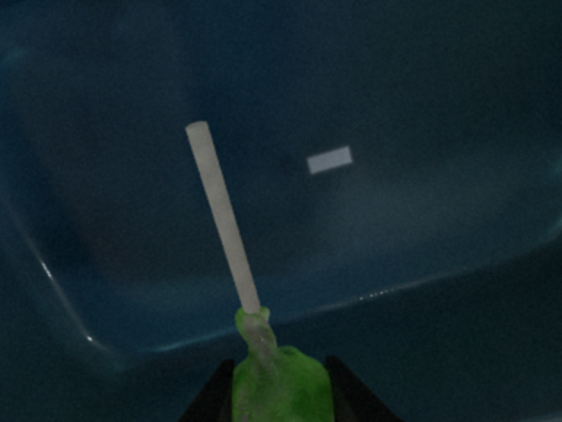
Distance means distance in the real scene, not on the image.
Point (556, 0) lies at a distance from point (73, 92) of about 16 cm.
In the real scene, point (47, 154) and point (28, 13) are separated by 4 cm, point to point.
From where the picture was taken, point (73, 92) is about 14 cm away.
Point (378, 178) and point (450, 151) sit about 3 cm from each other.
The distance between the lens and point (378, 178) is 16 cm.
